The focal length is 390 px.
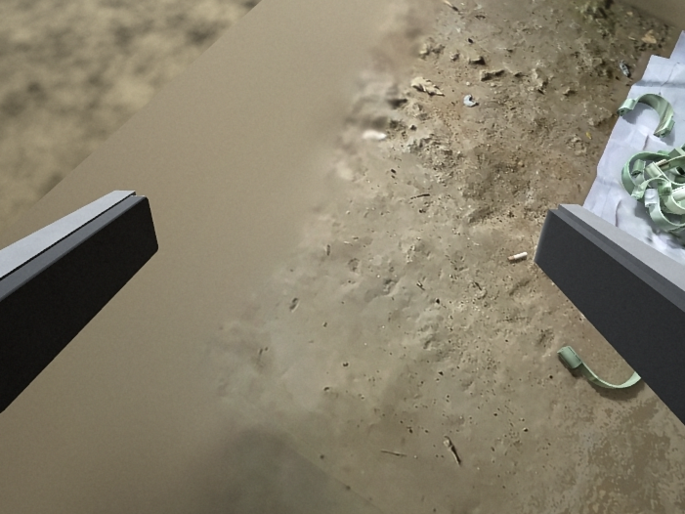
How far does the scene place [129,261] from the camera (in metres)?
0.074

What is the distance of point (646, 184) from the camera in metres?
0.761

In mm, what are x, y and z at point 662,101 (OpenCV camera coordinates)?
(707, -344, 860)

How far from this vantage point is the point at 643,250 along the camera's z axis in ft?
0.202

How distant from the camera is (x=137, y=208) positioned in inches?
3.00

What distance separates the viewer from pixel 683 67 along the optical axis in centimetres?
90.6

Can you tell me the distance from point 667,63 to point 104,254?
1248mm

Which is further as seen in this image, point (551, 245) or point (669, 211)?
point (669, 211)

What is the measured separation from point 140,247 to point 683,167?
3.427ft

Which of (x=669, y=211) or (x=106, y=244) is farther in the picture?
(x=669, y=211)

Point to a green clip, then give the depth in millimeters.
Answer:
[665,119], 849 millimeters

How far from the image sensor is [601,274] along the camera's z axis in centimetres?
6.3

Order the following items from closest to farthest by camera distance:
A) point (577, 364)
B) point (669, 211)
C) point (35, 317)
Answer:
point (35, 317) < point (577, 364) < point (669, 211)

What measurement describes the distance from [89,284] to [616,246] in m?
0.085

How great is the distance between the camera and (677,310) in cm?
4.9

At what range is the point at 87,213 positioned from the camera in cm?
6.9

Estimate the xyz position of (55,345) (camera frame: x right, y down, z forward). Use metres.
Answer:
(-0.040, 0.012, 0.055)
